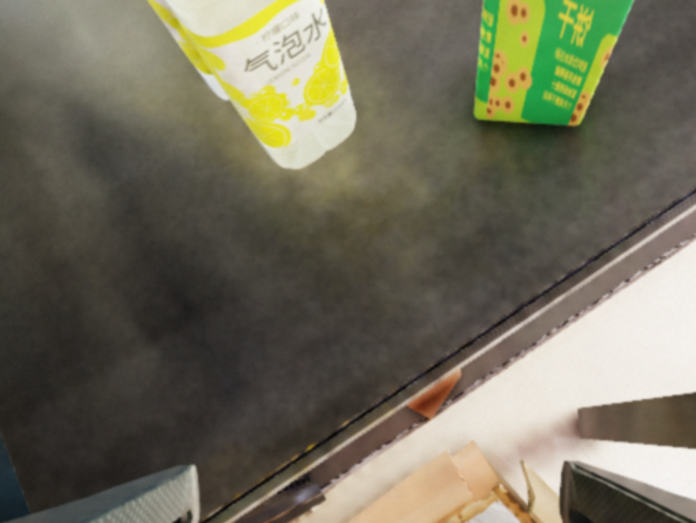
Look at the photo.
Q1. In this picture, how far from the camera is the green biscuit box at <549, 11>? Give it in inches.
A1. approximately 7.9 inches

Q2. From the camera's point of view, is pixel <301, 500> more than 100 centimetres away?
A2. no

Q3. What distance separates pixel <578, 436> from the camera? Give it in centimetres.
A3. approximately 71.4 centimetres

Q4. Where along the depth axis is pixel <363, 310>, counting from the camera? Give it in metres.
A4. approximately 0.259 metres

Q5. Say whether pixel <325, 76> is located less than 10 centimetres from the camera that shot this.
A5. no

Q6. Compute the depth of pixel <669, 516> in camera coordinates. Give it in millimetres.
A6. approximately 77 millimetres

